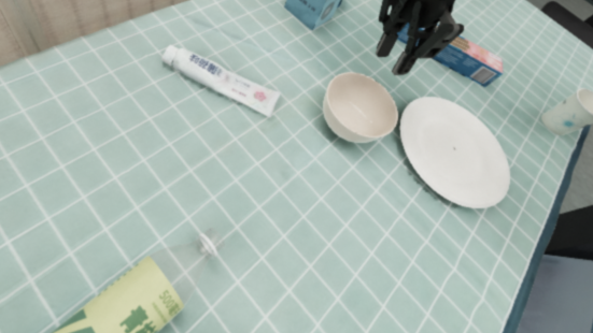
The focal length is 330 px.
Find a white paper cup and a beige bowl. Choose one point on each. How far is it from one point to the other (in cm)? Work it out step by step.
White paper cup: pixel (576, 115), depth ≈ 62.4 cm
Beige bowl: pixel (365, 99), depth ≈ 55.2 cm
Offset across the image ≈ 42.2 cm
Depth offset = 62.4 - 55.2 = 7.2 cm
Distance = sqrt(offset across the image^2 + depth offset^2) = sqrt(42.2^2 + 7.2^2) = 42.8 cm
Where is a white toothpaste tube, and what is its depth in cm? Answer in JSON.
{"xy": [235, 88], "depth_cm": 50.3}
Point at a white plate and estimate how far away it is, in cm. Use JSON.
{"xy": [446, 159], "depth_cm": 55.2}
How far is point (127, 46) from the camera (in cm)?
50.4
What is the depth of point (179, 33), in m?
0.544
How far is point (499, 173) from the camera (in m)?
0.555
